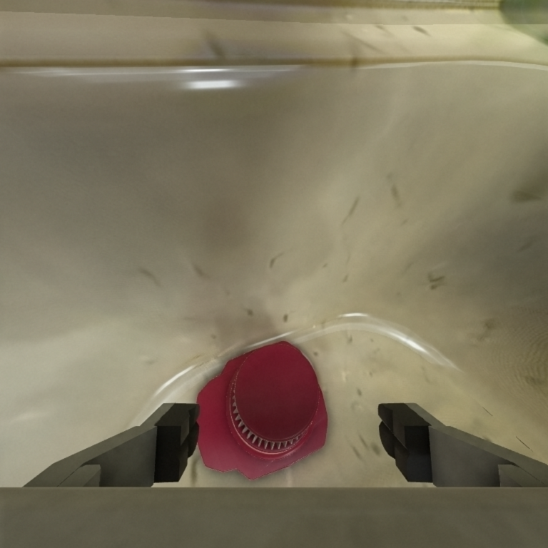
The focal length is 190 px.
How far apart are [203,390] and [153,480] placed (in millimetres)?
133

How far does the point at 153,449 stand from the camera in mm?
65

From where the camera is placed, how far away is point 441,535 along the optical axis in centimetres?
2.9

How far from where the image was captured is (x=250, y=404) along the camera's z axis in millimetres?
103

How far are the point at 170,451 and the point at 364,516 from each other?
6.5cm

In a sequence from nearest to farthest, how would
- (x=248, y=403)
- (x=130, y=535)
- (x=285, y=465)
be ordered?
(x=130, y=535) < (x=248, y=403) < (x=285, y=465)

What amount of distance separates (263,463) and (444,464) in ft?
0.49

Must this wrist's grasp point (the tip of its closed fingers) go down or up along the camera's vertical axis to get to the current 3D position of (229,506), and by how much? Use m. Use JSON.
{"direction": "up", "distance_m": 0.024}

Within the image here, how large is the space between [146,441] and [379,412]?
0.09m

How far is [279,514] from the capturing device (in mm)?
31

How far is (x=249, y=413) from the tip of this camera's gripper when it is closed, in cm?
2.7

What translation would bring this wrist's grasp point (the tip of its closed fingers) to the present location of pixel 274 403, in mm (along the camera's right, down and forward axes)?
(-6, 6, 19)

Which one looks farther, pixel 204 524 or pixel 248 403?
pixel 248 403

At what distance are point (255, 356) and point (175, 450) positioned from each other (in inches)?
2.24

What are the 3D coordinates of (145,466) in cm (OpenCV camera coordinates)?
(-4.1, 6.2, 6.3)

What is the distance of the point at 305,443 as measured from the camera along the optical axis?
0.17 metres

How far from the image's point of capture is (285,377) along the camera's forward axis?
0.11 metres

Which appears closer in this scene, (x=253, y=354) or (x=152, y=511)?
(x=152, y=511)

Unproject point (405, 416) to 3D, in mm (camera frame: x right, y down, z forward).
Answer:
(49, 53, 72)

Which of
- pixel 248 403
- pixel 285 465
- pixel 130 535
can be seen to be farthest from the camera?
pixel 285 465

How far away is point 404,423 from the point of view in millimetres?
68

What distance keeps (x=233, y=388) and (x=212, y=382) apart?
4.1 centimetres

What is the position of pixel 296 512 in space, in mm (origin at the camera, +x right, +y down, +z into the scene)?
(4, 39, 32)

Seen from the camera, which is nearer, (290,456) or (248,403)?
(248,403)

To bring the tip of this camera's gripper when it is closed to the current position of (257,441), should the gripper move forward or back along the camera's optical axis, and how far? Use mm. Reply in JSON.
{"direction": "forward", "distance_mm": 58}

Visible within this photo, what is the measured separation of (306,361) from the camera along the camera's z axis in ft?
0.38

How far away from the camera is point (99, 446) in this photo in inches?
2.23
